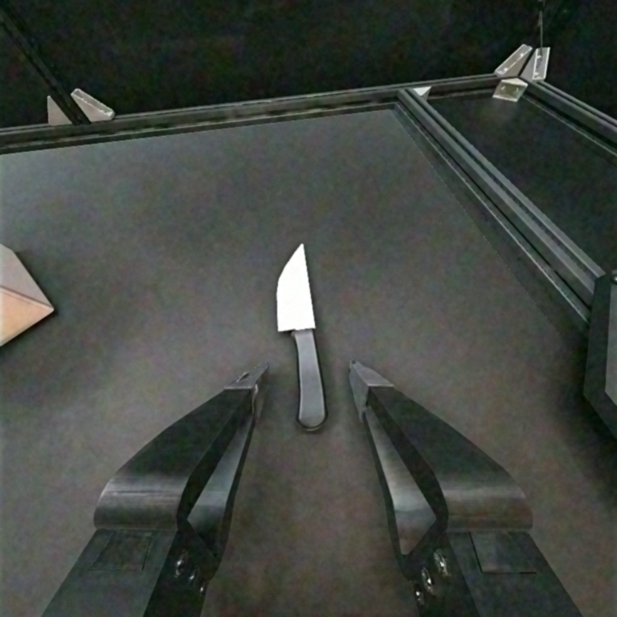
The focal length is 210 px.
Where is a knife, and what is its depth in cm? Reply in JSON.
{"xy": [316, 414], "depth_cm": 11.0}
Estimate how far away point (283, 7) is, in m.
0.228
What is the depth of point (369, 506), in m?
0.102
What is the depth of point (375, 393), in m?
0.091
